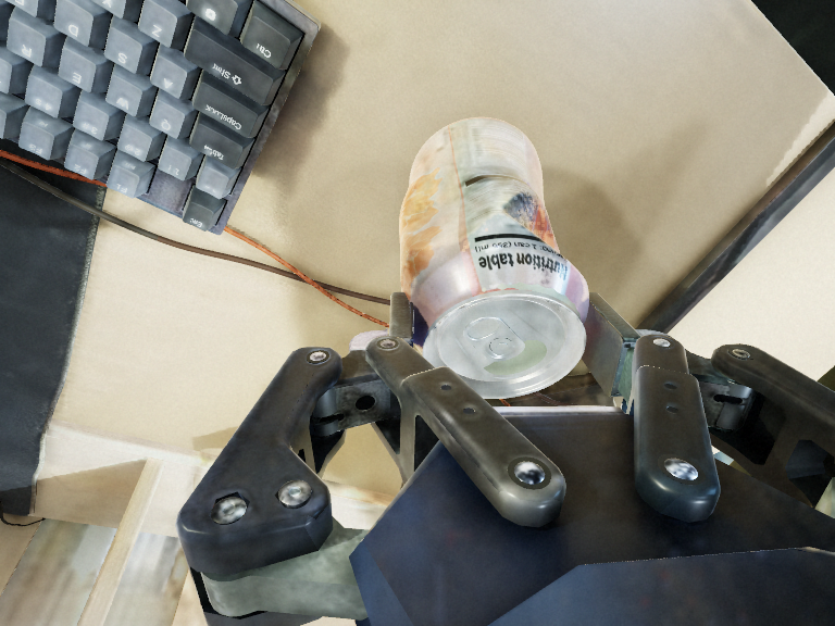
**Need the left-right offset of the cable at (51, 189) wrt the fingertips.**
For the cable at (51, 189): 24.3cm left.

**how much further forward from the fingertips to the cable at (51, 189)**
Roughly 12.2cm ahead of the tips.

